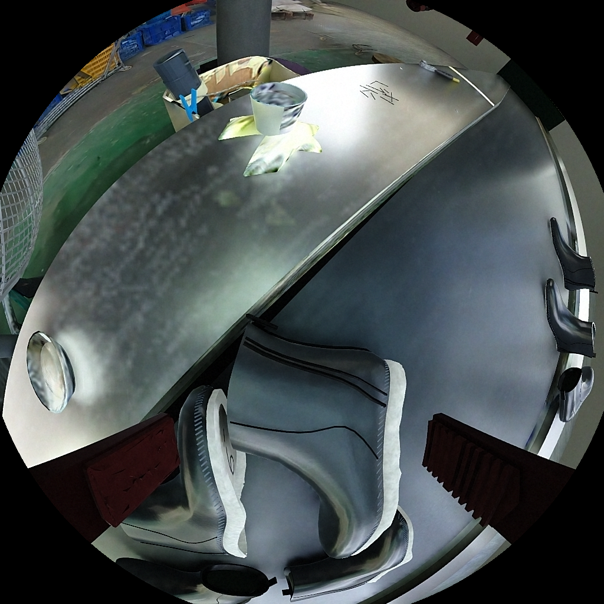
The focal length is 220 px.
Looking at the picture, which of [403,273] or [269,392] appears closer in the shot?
[269,392]

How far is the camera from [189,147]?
0.174 m

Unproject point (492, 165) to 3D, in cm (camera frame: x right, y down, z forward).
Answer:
(45.0, -32.3, 31.2)

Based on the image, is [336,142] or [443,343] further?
[443,343]

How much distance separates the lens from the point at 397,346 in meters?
0.221

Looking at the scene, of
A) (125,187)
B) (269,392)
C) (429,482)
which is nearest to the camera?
(269,392)

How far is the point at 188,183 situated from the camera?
0.171 meters

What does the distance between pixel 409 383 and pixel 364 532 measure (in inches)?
6.58

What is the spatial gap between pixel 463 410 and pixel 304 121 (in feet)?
1.408

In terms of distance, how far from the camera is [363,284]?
0.729 ft

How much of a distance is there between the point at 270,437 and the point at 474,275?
326 millimetres

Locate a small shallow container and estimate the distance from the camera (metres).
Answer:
(66, 387), 0.109 metres

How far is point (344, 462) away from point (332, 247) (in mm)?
197

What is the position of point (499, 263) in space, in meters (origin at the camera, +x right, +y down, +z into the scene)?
(0.340, -0.065, 0.268)

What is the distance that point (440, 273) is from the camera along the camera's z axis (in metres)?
0.241

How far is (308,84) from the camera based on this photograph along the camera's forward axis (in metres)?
0.209

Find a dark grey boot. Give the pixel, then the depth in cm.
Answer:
(289, 399), 14.1 cm

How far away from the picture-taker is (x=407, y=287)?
0.230 meters

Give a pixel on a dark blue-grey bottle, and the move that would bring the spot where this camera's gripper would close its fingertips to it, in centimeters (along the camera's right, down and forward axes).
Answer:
(191, 82), offset (-18.7, -42.6, 14.5)

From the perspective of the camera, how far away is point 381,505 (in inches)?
4.89
